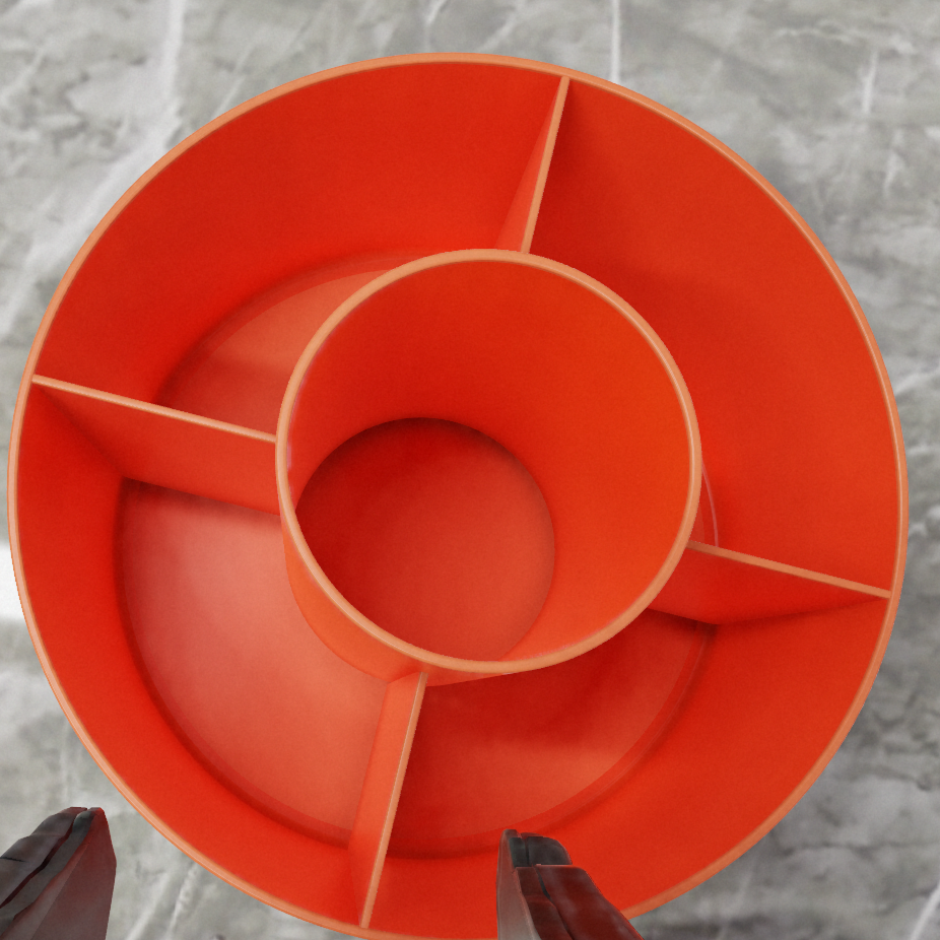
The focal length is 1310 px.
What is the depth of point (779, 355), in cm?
24.9
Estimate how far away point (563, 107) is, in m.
0.231
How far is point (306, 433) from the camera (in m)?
0.234
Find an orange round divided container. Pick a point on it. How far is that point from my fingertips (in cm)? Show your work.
Where the fingertips would meet: pixel (293, 800), depth ≈ 13.8 cm
Orange round divided container: pixel (540, 433), depth ≈ 26.5 cm
Forward = object depth - fingertip depth = 26.5 - 13.8 = 12.7 cm
Right of the fingertips ≈ 4.2 cm
Down from the fingertips ≈ -5.6 cm
Straight-line distance = √(forward² + right² + down²) = √(12.7² + 4.2² + (-5.6)²) = 14.5 cm
